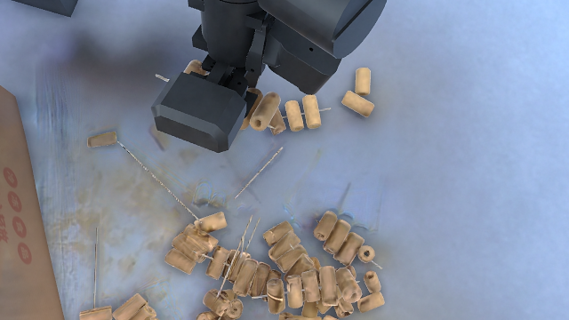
In terms of distance to the camera, between the spot at pixel (196, 240) and the spot at pixel (228, 125) the larger belongs to the spot at pixel (196, 240).
The actual distance between the skewer at (92, 313) and the tan cylinder at (276, 301) is close to 23 centimetres.
Of the spot at pixel (15, 276) and the spot at pixel (343, 225), the camera is closer to the spot at pixel (15, 276).
The skewer at (92, 313) appears at a camera distance of 65 centimetres.
From where the picture was taken, the tan cylinder at (276, 301) is about 61 centimetres away.
